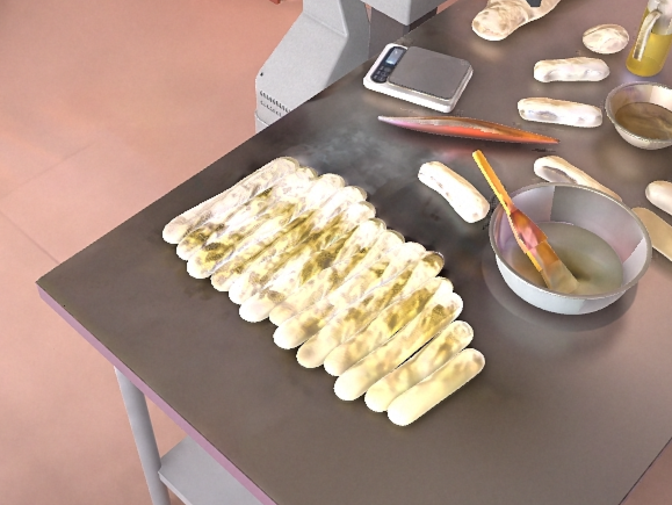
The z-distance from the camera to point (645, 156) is 1.6 meters.
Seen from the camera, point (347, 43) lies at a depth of 2.4 meters.
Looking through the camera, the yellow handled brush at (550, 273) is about 1.4 meters away.
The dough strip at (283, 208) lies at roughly 1.5 meters from the camera.
